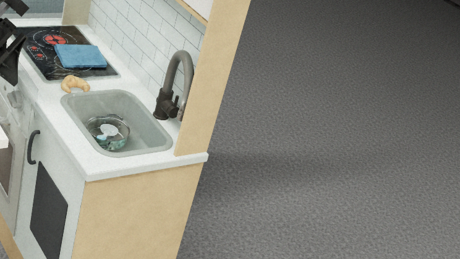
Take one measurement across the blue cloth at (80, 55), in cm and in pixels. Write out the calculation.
Actual size ≈ 10.9 cm
Edges: (58, 55), (102, 55)
Size in the image = 102 − 58 = 44 px
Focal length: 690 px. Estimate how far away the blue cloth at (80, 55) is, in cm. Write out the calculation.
Depth = focal length × actual size ÷ size in the image = 690 × 10.9 ÷ 44 = 170.9 cm
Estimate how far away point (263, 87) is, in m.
3.262
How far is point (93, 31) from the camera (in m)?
1.831
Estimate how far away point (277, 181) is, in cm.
261.2
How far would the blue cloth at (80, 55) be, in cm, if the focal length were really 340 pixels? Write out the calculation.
Depth = focal length × actual size ÷ size in the image = 340 × 10.9 ÷ 44 = 84.2 cm
